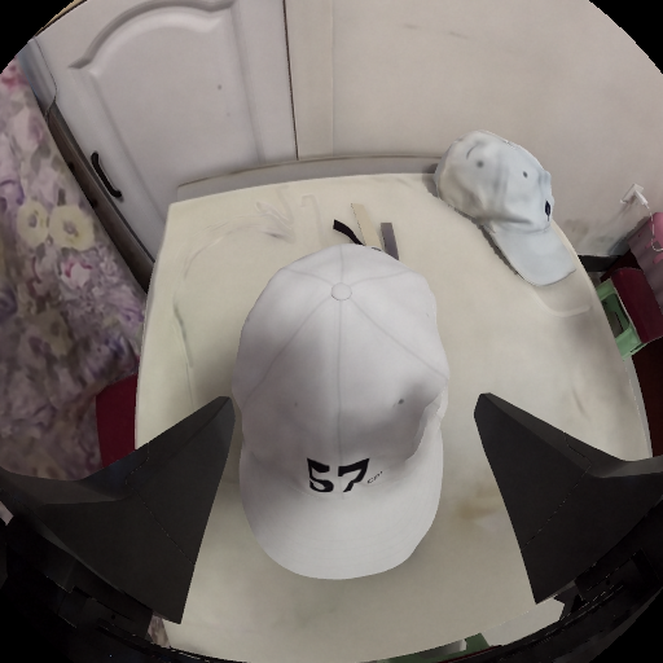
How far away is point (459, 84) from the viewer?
345 mm

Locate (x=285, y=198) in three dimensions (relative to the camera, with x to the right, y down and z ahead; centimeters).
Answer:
(-7.1, -20.4, 41.0)

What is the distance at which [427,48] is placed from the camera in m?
0.286

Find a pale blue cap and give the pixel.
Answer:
[506,201]

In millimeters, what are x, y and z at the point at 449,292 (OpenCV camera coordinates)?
(147, -49, 337)

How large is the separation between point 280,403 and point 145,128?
539 mm

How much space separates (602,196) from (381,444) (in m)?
1.057

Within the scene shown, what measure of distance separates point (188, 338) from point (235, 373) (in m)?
0.179

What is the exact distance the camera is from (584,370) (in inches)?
11.34

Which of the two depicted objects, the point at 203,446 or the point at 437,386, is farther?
the point at 437,386

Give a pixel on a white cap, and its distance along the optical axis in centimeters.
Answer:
[324,431], 14.9 centimeters

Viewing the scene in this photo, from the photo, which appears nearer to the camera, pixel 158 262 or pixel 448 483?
pixel 448 483

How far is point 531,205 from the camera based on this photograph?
1.006 feet

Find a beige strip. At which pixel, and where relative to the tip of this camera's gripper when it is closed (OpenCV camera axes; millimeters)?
[360,210], offset (33, -202, 298)

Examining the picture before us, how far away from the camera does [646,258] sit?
0.616 m

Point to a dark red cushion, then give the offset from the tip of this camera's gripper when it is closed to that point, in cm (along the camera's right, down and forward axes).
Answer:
(633, 298), offset (103.4, -14.1, 50.6)

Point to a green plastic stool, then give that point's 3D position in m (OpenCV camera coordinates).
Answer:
(611, 299), at (1.244, -0.141, 0.848)

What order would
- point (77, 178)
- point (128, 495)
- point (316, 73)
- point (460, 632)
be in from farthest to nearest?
1. point (77, 178)
2. point (316, 73)
3. point (460, 632)
4. point (128, 495)

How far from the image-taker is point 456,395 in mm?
285

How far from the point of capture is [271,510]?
18.6 cm

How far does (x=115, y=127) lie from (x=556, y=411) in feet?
2.667

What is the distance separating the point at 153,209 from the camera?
20.85 inches
